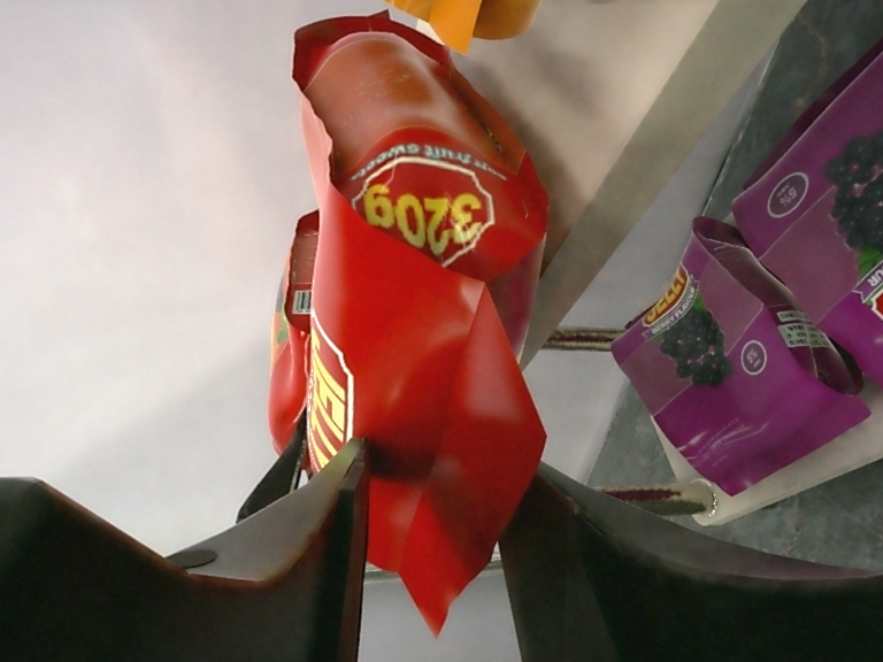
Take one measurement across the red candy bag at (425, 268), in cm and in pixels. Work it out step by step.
True span ≈ 19.8 cm
Edges: (415, 29), (441, 630)
Span in pixels = √((441 - 415)² + (630 - 29)²) = 602 px
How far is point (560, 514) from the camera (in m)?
0.081
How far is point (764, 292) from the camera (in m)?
0.338
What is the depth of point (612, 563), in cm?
6.4
